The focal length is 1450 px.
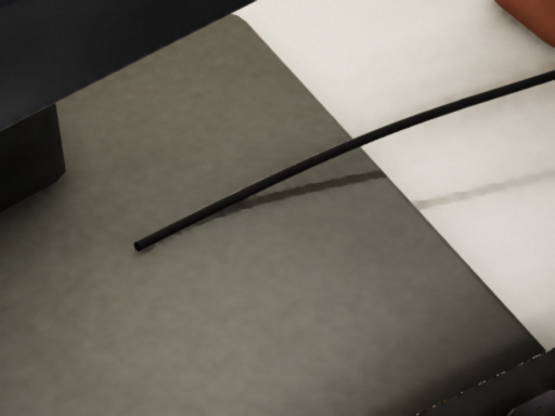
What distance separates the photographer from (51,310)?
16.24 inches

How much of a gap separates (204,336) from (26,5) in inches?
5.65

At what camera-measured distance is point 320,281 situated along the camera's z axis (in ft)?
1.380

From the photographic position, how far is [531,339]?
0.403 meters

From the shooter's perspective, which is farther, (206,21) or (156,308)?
(156,308)

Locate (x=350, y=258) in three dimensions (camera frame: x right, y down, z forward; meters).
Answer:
(0.022, 0.015, 0.428)

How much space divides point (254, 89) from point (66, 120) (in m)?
0.064

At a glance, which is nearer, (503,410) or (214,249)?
(503,410)

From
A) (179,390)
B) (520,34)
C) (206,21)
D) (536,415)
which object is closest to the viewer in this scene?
(206,21)

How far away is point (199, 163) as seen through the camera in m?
0.461

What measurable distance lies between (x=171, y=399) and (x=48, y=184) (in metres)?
0.098

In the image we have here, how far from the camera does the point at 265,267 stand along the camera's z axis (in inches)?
16.74

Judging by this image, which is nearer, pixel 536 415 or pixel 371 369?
pixel 536 415

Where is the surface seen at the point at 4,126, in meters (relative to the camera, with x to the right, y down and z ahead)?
(-0.056, -0.017, 0.297)

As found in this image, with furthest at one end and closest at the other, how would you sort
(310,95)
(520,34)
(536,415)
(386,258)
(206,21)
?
(520,34) → (310,95) → (386,258) → (536,415) → (206,21)

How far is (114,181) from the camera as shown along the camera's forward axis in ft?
1.491

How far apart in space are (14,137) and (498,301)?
0.151 m

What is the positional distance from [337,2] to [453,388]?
0.204m

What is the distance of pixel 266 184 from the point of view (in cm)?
44.6

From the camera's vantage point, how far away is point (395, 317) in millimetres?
409

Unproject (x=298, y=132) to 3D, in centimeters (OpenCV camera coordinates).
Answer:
(0.7, -2.5, 47.2)

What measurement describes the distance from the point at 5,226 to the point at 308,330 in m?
0.101

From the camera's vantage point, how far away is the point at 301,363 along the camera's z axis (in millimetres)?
397
